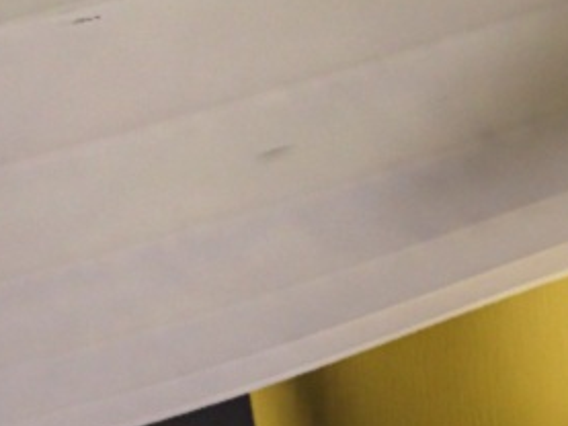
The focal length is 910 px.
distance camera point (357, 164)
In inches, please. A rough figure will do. 5
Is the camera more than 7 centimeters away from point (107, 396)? Yes.
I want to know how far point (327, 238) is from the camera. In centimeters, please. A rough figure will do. 14
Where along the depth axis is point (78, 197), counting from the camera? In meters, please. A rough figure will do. 0.12
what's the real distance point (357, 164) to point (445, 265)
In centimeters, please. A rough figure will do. 4
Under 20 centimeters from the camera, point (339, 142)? Yes.
